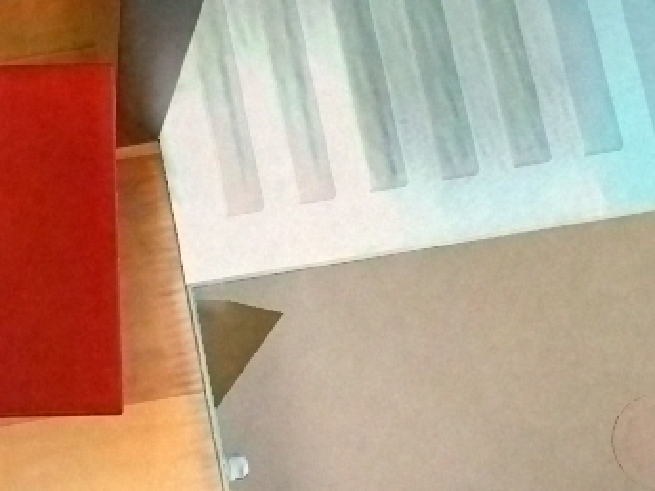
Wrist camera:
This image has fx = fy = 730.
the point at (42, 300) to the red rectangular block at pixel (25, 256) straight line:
8 millimeters
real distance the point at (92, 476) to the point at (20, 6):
118 millimeters
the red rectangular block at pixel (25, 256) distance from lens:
112 millimeters
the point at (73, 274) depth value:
115 millimeters
